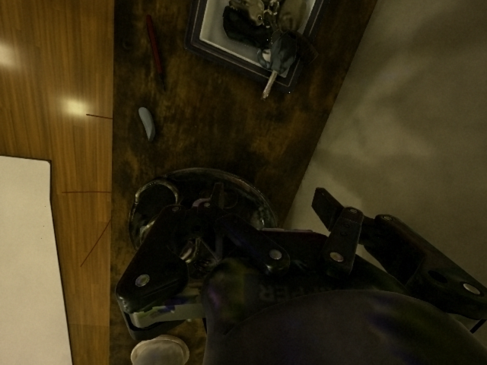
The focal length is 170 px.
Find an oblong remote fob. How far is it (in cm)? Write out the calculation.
Pixel: (240, 29)
Edge pixels: (222, 19), (270, 42)
Size in pixels = √((270 - 222)² + (42 - 19)²) = 53 px
Actual size ≈ 6.9 cm
Distance = focal length · actual size / size in pixels = 170 · 6.9 / 53 = 22.1 cm
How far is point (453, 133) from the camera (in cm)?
13.6
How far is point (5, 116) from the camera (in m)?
0.900
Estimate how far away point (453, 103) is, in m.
0.139
